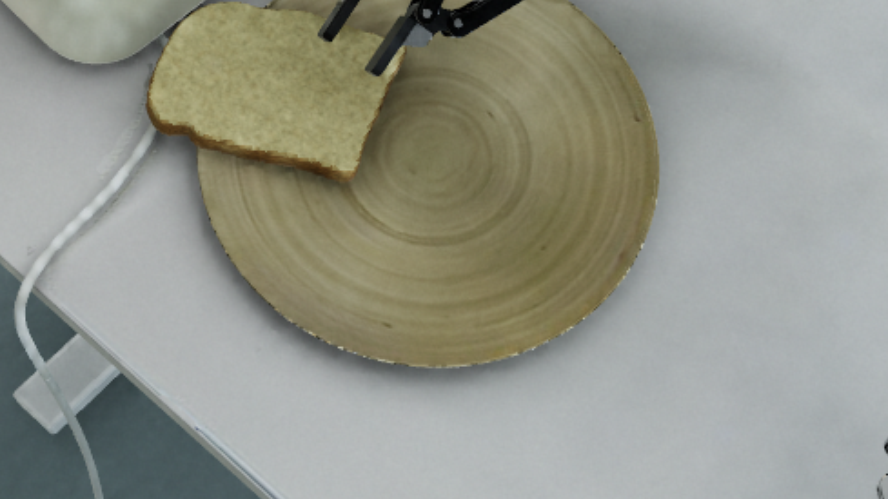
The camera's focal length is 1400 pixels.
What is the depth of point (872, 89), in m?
0.986
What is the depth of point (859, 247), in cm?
94.3
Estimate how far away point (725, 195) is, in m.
0.949
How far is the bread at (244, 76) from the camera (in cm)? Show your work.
True size ≈ 14.4 cm
Edges: (163, 49), (375, 120)
Size in the image = √((375 − 163)² + (120 − 49)²) = 224 px
Depth = focal length × true size / size in the image = 1400 × 14.4 / 224 = 90.0 cm
